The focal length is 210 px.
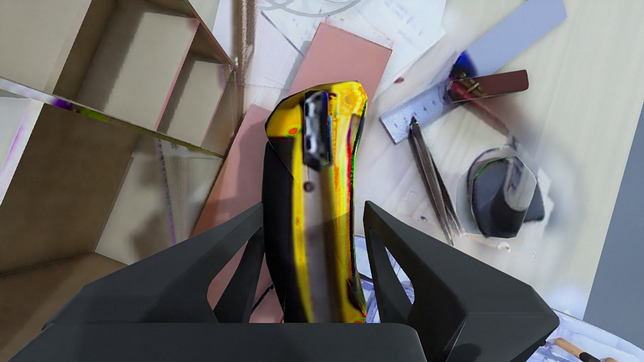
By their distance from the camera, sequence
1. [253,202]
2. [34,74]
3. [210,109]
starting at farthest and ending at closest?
[210,109], [253,202], [34,74]

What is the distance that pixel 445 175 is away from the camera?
0.633 ft

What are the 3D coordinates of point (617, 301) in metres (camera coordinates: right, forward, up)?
(1.374, 0.986, -0.563)

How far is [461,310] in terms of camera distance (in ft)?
0.13

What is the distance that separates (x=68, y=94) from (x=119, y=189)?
8.3 centimetres

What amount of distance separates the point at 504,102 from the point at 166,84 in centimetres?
27.4

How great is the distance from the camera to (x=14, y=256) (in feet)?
0.44

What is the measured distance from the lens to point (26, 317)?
112mm

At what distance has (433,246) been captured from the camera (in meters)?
0.06

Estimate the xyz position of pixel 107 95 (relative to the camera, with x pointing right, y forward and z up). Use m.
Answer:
(-0.137, 0.135, 0.054)

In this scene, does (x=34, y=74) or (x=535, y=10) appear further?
(x=535, y=10)

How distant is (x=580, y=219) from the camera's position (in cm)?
19.0

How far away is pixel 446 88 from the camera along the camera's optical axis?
0.20 meters

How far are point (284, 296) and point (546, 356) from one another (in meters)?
0.20

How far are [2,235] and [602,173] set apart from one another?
44.8 centimetres

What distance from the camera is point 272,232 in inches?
4.14

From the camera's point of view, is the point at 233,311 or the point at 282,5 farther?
the point at 282,5
